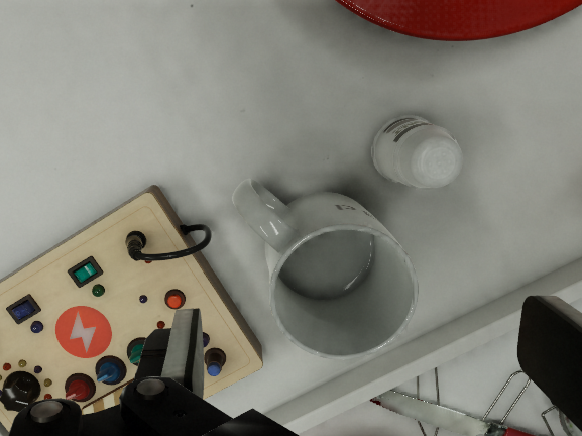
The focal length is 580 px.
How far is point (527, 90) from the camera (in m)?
0.378
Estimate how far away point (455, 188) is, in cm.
39.7
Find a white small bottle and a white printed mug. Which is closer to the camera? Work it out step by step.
White small bottle: pixel (405, 153), depth: about 33.4 cm
White printed mug: pixel (329, 260), depth: about 40.8 cm
Depths: 33.4 < 40.8
Answer: white small bottle
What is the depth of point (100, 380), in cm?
39.6
